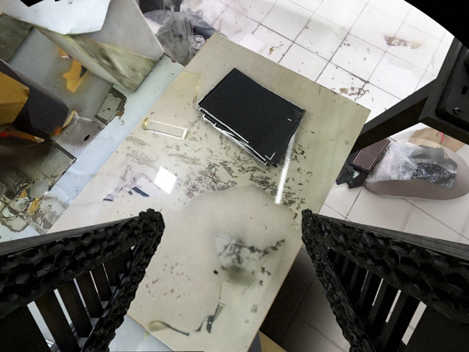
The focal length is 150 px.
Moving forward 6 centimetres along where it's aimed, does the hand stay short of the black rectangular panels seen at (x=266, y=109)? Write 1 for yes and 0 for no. 1
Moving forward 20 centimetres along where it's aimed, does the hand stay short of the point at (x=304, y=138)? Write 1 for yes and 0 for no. 0
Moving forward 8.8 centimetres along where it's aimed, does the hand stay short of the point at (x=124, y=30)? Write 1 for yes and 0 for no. 1
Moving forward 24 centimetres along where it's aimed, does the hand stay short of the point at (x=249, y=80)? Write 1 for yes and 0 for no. 0
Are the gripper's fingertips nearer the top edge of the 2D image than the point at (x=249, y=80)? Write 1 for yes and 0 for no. 0.
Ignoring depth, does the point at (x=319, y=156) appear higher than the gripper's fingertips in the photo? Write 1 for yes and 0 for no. 1.
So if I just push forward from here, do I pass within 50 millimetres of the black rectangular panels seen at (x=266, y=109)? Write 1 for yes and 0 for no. 0
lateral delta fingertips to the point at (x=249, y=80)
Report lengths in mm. 23 millimetres to the right, approximately.
